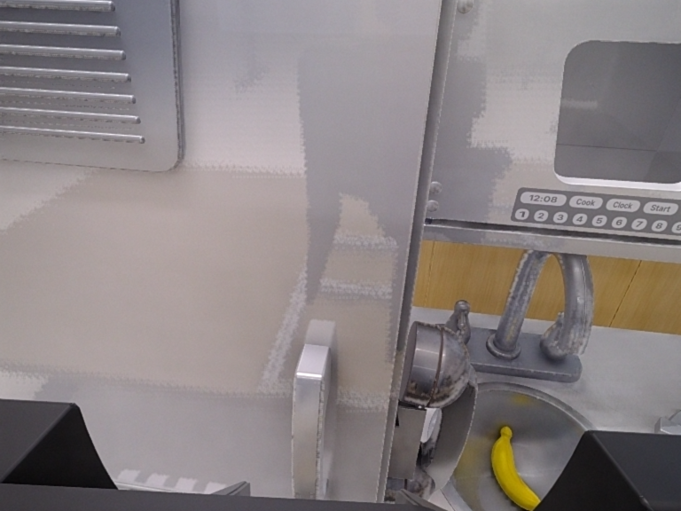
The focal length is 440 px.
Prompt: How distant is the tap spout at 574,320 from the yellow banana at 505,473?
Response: It's about 179 mm.

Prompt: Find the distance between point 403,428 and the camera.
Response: 255 mm from the camera.

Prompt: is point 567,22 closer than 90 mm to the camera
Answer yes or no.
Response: no

